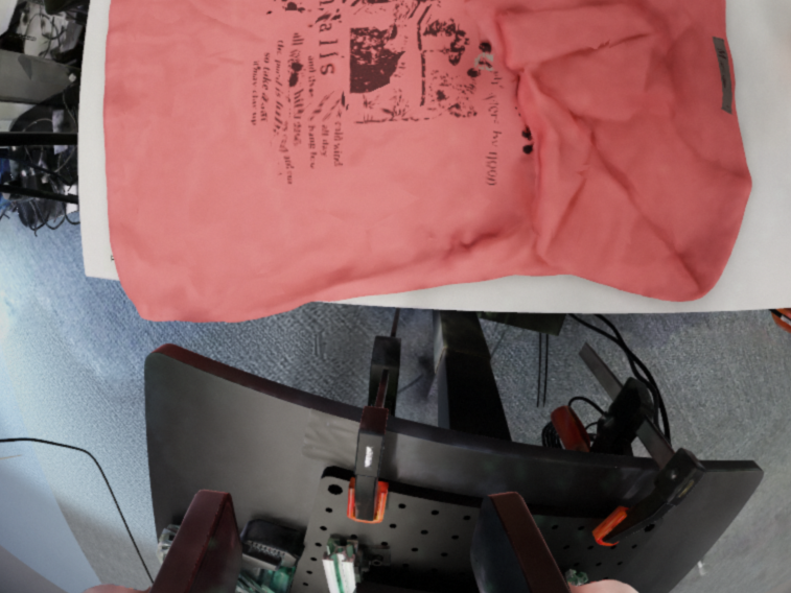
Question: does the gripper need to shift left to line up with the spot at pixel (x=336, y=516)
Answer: Yes

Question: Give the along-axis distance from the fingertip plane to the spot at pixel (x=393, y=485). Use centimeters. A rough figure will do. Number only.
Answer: 17

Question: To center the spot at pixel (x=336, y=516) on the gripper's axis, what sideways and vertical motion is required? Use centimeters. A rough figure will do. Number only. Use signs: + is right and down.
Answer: [-1, 18]

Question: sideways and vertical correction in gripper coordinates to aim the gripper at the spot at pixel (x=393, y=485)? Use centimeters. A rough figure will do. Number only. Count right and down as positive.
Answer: [3, 14]

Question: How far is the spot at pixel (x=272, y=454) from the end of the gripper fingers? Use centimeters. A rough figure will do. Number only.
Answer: 24

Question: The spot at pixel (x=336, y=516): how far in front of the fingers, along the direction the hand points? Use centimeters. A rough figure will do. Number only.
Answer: 18

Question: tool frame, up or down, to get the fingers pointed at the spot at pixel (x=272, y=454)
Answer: down

